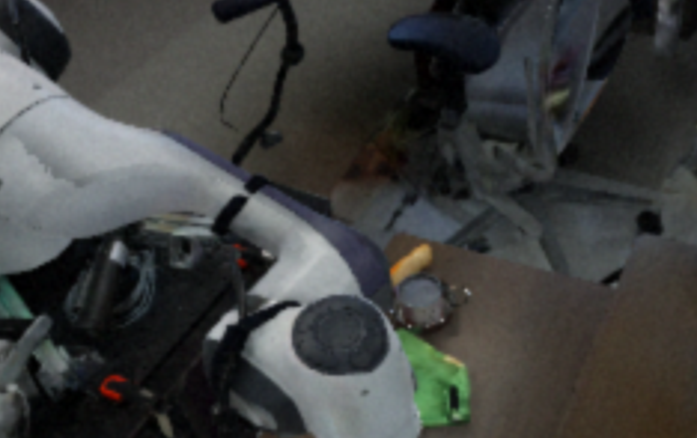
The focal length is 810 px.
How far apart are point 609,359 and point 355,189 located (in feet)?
5.394

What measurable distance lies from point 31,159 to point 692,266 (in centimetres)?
79.4

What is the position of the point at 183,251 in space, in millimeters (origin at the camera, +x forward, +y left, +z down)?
(1280, 248, 53)

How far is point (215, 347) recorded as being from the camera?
641 millimetres

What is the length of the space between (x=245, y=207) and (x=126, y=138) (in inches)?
4.26

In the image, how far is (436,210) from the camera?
7.835 ft

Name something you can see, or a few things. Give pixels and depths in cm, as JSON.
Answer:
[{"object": "black cylinder", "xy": [105, 284], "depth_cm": 119.6}]

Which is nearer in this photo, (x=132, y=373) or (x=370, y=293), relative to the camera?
(x=370, y=293)

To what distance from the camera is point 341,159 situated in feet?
8.737

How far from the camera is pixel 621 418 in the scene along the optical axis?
2.901ft

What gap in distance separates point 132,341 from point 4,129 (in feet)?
1.885

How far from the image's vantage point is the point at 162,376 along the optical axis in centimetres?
113.4

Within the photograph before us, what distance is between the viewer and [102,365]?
1.147 m

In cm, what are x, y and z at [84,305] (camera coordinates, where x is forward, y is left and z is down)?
(117.7, 36.3, 12.3)

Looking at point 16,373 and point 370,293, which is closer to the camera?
point 370,293

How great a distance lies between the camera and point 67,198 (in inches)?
25.96

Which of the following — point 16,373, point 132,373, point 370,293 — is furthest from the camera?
point 132,373

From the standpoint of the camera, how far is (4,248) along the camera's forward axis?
3.992 feet
